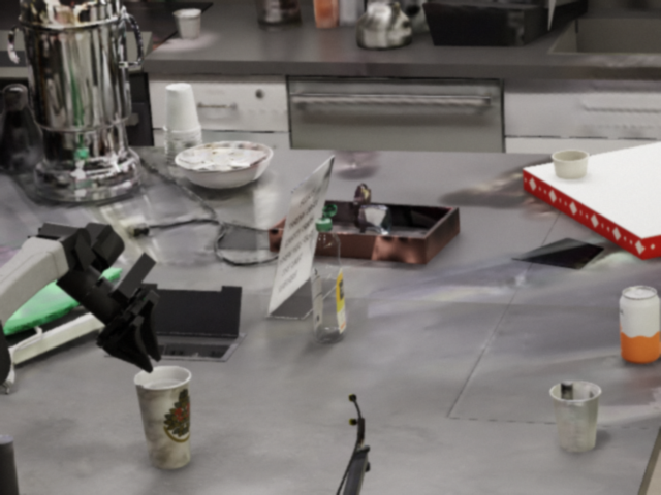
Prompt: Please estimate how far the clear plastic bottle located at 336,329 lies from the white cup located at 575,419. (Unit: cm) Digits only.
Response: 65

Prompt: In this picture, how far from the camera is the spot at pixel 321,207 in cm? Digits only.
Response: 459

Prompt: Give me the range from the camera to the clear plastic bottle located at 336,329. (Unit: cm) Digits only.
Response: 434

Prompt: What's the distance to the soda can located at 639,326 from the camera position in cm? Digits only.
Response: 414

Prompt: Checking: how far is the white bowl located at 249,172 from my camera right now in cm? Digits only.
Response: 518

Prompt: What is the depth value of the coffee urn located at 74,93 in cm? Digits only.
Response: 513

